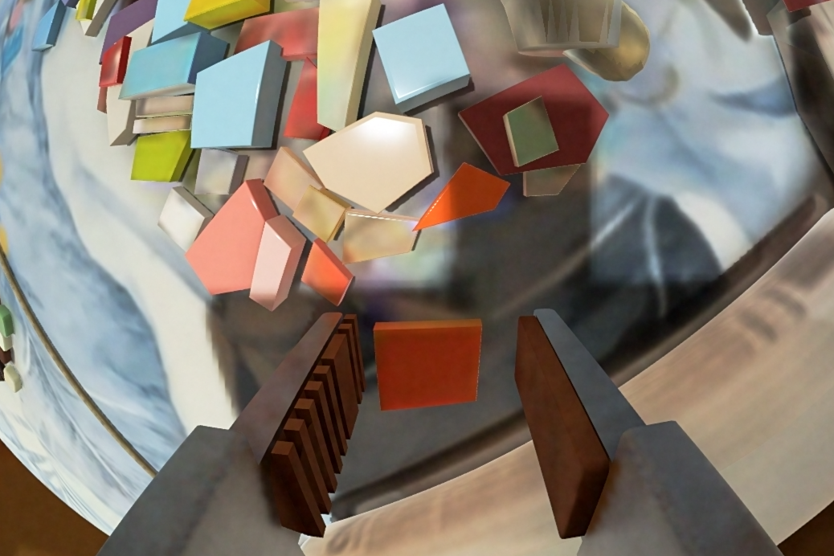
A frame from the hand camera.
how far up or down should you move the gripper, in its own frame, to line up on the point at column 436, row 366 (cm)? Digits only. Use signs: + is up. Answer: -0.7
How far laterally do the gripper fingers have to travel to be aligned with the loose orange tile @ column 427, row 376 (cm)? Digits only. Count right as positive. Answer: -0.3
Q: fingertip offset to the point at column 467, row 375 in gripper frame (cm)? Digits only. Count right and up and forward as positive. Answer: +0.6, -1.0, +0.5
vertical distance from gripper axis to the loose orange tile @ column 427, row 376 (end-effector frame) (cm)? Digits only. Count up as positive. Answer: -1.0
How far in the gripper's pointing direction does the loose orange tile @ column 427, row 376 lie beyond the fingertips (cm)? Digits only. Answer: 0.5
